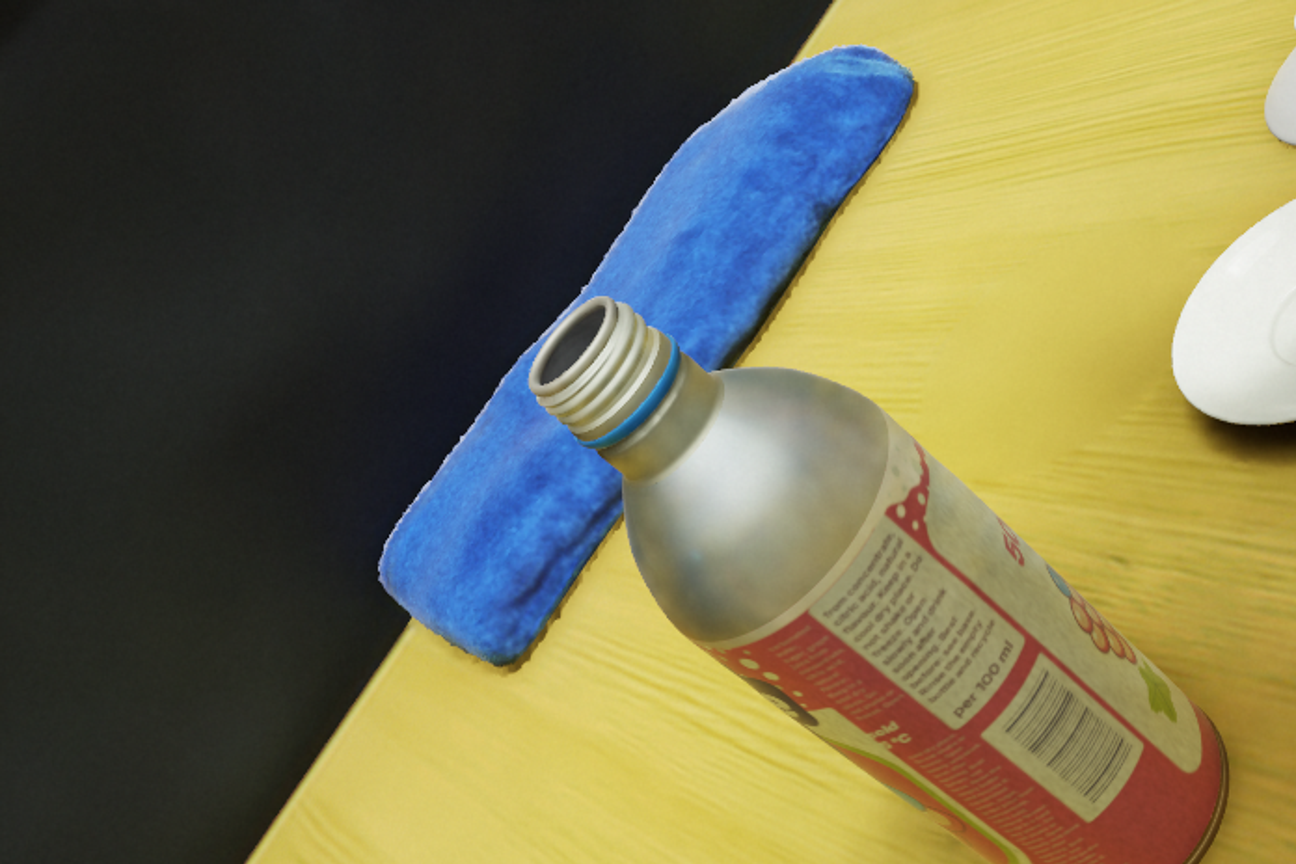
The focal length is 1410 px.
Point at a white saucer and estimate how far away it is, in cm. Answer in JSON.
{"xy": [1291, 324], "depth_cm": 41.8}
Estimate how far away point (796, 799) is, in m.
0.459
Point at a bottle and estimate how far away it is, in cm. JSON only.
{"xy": [725, 526], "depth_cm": 27.8}
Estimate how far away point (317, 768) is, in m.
0.750
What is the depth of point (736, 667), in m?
0.300
